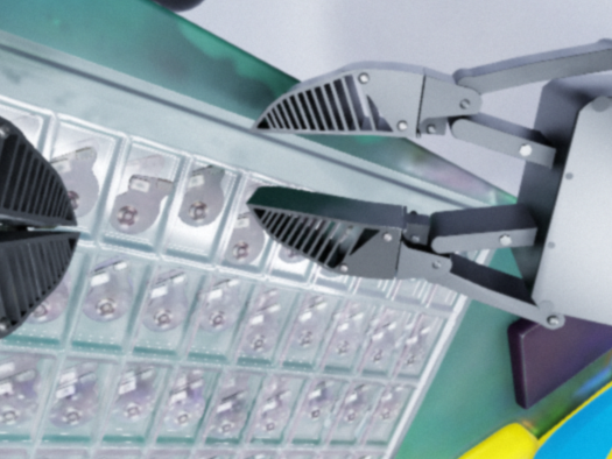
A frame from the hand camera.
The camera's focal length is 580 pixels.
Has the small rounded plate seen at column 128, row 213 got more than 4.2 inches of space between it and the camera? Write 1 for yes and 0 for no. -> 1
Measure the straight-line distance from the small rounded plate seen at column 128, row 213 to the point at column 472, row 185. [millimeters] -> 192 millimeters
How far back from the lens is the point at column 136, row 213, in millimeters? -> 231 millimeters
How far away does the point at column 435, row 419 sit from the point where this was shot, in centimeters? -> 39.3 centimeters
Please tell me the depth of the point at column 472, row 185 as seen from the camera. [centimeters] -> 33.1 centimeters
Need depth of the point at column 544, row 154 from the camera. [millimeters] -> 207 millimeters
